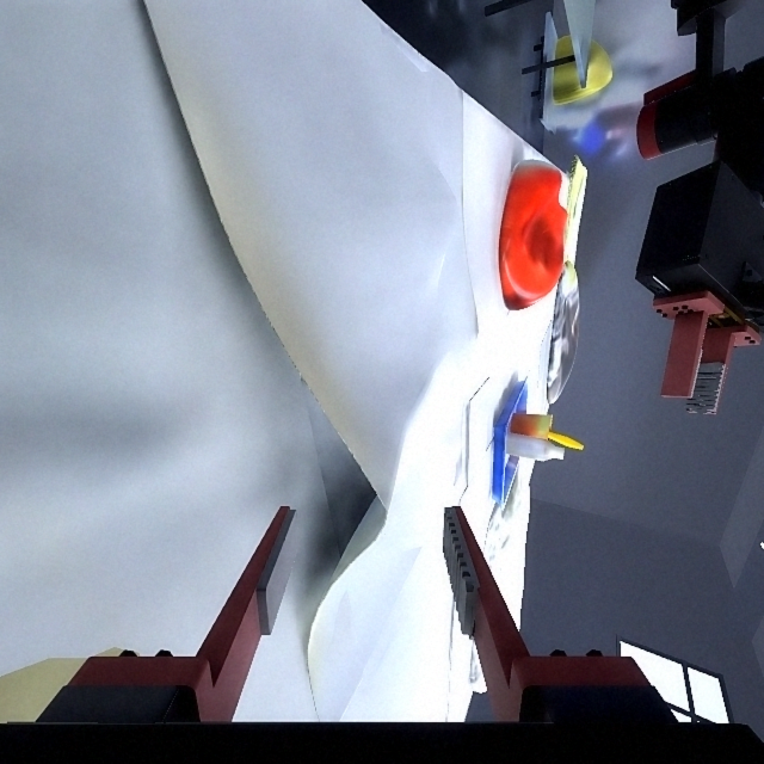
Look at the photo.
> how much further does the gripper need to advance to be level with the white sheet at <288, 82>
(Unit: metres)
0.061 metres
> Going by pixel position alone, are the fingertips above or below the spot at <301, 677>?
above
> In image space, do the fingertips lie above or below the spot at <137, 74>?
below
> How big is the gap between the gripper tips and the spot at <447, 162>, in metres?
0.336 metres
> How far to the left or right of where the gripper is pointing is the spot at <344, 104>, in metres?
left 0.015 metres
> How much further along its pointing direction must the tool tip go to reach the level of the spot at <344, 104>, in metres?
0.093 metres
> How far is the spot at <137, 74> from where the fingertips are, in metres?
0.179 metres
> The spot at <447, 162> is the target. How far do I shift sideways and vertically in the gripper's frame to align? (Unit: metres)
right 0.066 metres and up 0.208 metres
